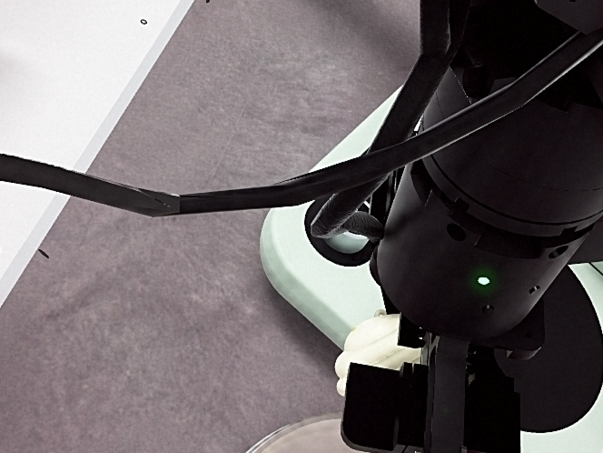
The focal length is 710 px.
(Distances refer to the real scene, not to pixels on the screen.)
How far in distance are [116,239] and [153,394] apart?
0.101 m

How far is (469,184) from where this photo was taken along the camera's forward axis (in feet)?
0.568

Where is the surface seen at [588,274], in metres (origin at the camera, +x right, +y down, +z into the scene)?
(0.211, 0.035, 0.508)

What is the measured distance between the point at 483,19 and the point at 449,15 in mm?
21

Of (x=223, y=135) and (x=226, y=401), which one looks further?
(x=223, y=135)

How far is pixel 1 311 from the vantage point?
1.311 ft

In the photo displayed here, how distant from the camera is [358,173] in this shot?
0.395 ft

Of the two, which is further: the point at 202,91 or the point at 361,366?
the point at 202,91

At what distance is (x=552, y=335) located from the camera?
465 millimetres

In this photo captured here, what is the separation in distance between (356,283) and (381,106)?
15.1 centimetres

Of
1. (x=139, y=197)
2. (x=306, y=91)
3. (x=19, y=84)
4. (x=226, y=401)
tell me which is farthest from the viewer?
(x=306, y=91)

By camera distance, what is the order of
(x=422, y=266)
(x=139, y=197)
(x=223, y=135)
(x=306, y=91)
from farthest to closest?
(x=306, y=91)
(x=223, y=135)
(x=422, y=266)
(x=139, y=197)

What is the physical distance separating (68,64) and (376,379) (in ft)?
1.178

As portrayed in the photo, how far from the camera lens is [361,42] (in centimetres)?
63.1

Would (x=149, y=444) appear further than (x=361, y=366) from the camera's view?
Yes

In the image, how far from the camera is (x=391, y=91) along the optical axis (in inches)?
24.15

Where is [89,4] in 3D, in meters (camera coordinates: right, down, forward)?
(-0.155, -0.163, 0.535)

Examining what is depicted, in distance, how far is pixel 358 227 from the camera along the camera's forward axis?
8.34 inches

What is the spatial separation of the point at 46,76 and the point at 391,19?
322mm

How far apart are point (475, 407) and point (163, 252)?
0.275m

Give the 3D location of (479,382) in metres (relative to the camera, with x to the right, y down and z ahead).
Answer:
(0.059, 0.052, 0.229)

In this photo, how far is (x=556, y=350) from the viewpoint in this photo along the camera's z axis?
46.0 centimetres

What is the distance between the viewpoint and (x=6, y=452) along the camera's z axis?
1.196 feet
